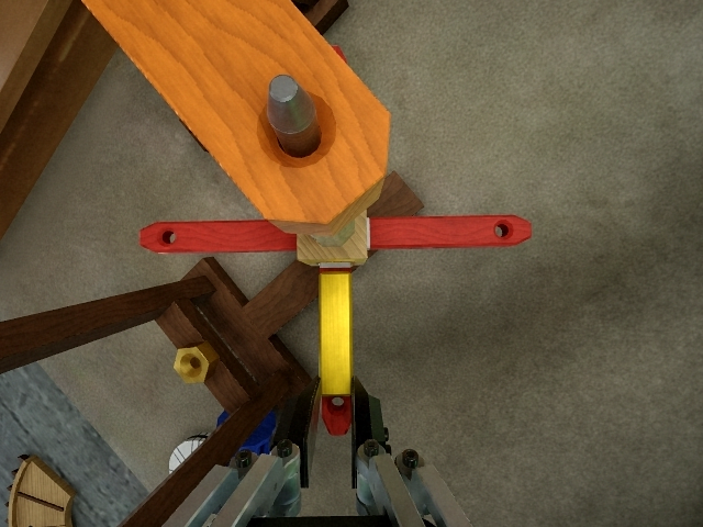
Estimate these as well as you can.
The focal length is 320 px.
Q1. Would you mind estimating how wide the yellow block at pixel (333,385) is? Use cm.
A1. ~2 cm.

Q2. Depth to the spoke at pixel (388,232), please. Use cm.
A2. ~19 cm.

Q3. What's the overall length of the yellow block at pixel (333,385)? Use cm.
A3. ~7 cm.

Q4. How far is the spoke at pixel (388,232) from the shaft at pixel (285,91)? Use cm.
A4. ~14 cm.

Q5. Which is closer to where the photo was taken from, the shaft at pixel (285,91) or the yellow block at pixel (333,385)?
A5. The shaft.

